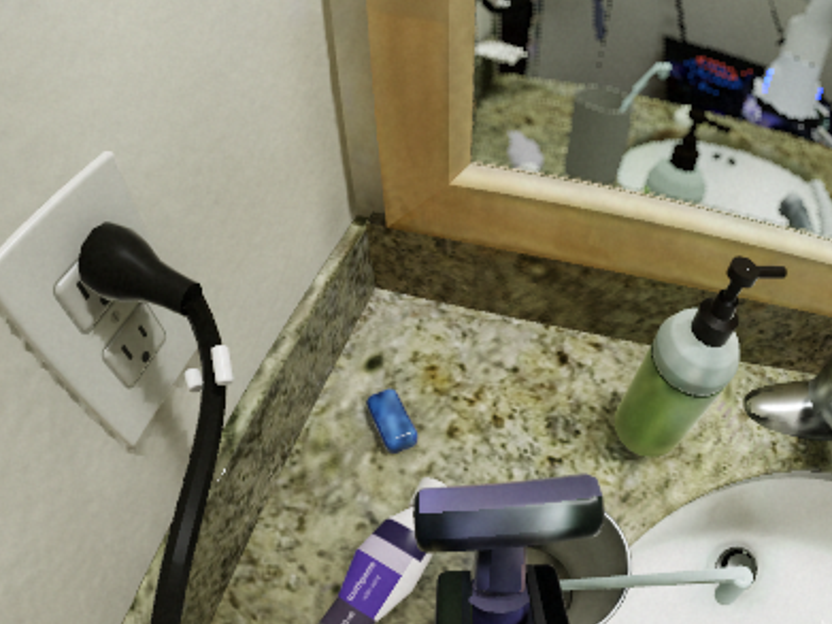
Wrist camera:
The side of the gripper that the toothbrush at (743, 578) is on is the right.
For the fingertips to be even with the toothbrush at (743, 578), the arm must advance 37 mm.
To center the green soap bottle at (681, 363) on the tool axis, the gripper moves 129 mm to the right and 21 mm down.
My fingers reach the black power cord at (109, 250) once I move 129 mm to the left, 62 mm up and 70 mm forward.
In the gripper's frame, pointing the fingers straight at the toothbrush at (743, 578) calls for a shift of 97 mm to the right and 53 mm down.
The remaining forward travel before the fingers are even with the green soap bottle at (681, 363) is 179 mm.
